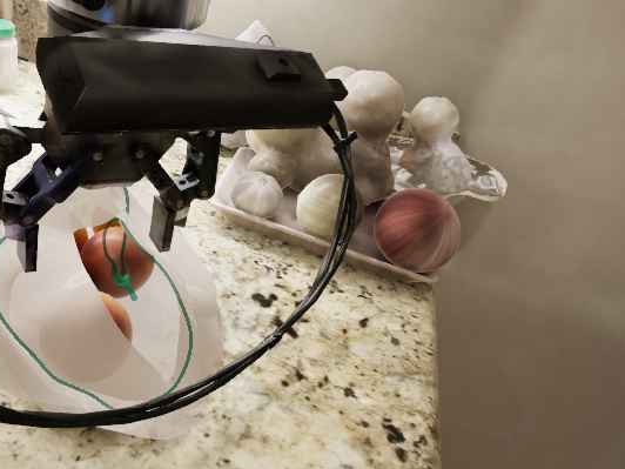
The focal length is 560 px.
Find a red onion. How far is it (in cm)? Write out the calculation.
Position in the image: (409, 235)
Opposite edges: (373, 230), (460, 230)
Size in pixels = 460 - 373 = 87 px
Actual size ~ 9.2 cm
Distance = focal length * actual size / size in pixels = 560 * 9.2 / 87 = 59.2 cm
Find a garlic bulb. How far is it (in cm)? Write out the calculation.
Position in the image: (254, 193)
Opposite edges: (233, 184), (281, 203)
Size in pixels = sqrt((281 - 233)**2 + (203 - 184)**2) = 52 px
Actual size ~ 5.8 cm
Distance = focal length * actual size / size in pixels = 560 * 5.8 / 52 = 62.5 cm
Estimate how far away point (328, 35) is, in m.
0.782
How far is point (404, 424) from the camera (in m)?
0.480
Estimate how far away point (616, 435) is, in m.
1.021
